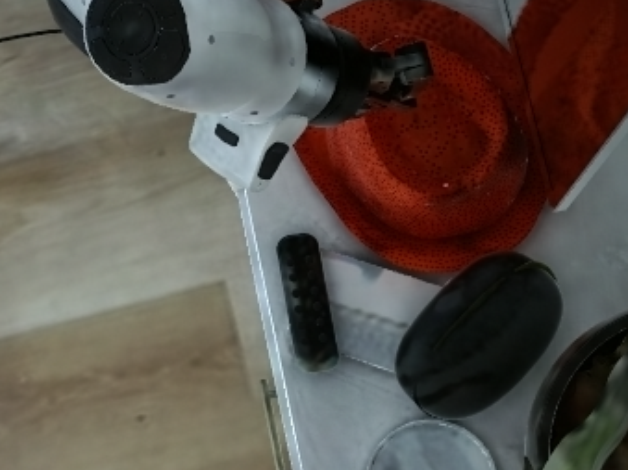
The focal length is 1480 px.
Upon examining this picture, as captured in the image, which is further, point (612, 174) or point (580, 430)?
point (612, 174)

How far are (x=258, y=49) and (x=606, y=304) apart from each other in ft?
1.652

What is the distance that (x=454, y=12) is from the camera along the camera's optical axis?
1336 millimetres

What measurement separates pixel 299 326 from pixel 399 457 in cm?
14.2

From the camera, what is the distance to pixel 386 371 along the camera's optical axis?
1.295 meters

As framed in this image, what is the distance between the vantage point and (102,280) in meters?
1.939

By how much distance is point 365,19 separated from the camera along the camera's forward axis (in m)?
1.345

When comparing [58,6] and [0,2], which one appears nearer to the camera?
[58,6]

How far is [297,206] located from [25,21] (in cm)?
82.0

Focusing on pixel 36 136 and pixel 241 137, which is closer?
pixel 241 137

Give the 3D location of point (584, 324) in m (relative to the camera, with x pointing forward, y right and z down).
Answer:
(1.291, 0.237, 0.079)

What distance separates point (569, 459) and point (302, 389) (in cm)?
53.6

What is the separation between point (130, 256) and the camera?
1942mm

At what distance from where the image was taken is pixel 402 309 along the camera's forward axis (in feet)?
4.228

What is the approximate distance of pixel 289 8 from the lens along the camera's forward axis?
0.977 metres

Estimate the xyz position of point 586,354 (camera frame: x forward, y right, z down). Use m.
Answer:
(1.054, 0.195, 0.086)

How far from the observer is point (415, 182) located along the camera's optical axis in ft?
4.040

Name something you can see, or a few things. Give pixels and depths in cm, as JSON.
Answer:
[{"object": "black dimpled handle", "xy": [299, 259], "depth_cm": 129.1}]
